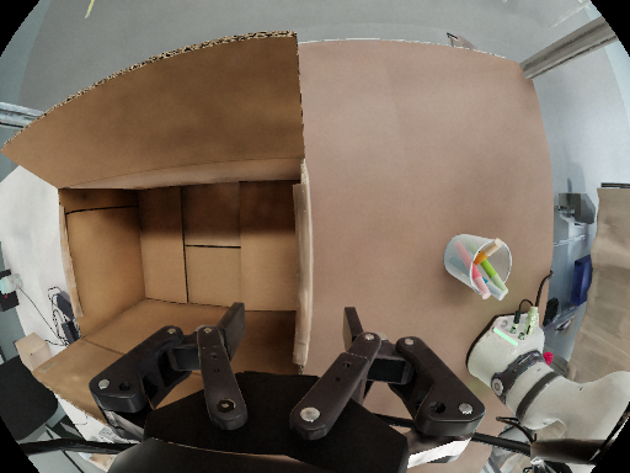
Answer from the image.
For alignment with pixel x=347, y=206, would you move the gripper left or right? Right
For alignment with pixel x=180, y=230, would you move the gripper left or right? Left
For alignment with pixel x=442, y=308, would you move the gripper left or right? Right
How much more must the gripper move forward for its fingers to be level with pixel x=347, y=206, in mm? 258 mm
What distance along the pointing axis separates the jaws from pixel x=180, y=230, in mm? 245 mm
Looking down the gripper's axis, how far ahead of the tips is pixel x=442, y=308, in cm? 25.7 cm
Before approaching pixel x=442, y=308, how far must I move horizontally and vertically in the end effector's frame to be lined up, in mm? Right by 259 mm, down by 126 mm
